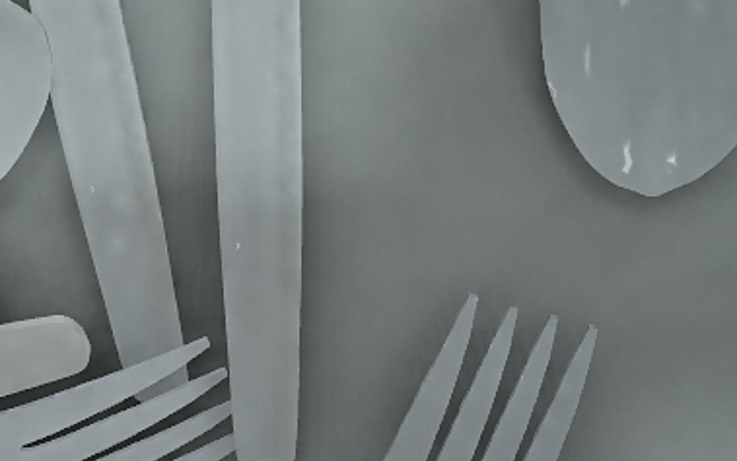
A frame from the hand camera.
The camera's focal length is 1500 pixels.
* **point (693, 337) z distance from camera (centimetres):** 22.6
* **camera range to point (627, 35) (centimetres):** 19.6
* **point (168, 378) depth estimate (centimetres):** 22.2
